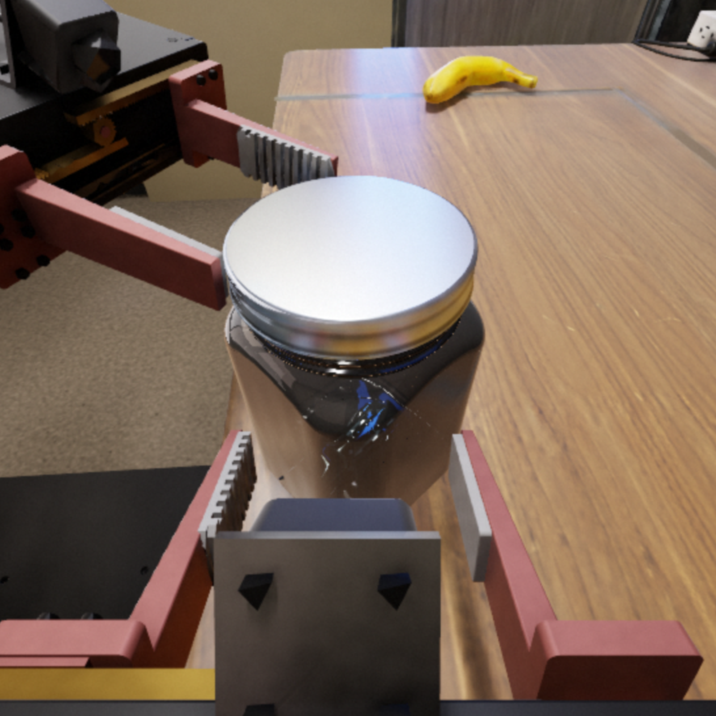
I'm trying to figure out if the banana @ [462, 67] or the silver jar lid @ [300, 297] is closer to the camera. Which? The silver jar lid
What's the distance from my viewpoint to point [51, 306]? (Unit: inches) Approximately 64.5 inches
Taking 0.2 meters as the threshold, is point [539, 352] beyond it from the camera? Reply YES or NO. YES
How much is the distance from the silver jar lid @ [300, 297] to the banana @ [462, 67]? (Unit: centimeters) Approximately 59.3 centimeters
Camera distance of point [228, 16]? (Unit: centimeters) Approximately 160.2 centimeters
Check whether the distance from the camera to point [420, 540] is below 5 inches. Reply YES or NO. YES
